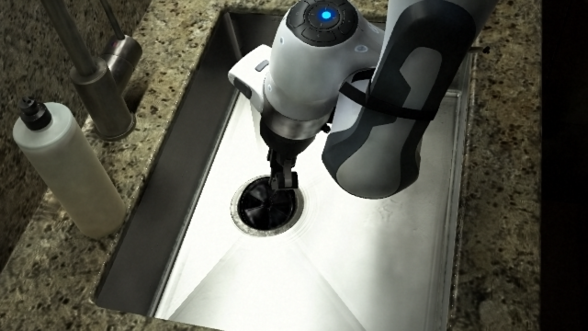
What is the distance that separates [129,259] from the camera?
0.792 m

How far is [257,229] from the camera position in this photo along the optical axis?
93.5 cm

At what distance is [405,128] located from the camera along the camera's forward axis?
1.845ft

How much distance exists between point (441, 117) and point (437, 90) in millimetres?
509

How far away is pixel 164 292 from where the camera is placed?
0.877 m

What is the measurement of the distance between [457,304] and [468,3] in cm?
32.8

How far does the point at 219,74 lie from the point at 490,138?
449 millimetres

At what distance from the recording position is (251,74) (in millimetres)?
751

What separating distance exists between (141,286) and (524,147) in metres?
0.518

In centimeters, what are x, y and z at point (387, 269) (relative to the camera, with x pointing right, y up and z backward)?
(12.9, -14.4, -86.8)

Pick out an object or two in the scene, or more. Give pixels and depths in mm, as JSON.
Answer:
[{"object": "faucet spout", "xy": [75, 41], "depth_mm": 733}, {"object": "white soap bottle", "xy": [73, 184], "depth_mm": 673}]

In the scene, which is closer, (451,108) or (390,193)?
(390,193)

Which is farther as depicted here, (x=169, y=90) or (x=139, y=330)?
(x=169, y=90)

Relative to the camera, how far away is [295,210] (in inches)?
37.31

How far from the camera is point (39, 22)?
0.754 meters

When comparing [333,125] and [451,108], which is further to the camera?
[451,108]

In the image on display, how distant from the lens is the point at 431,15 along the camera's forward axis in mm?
471

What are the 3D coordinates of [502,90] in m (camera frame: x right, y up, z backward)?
(0.274, 0.099, -0.830)
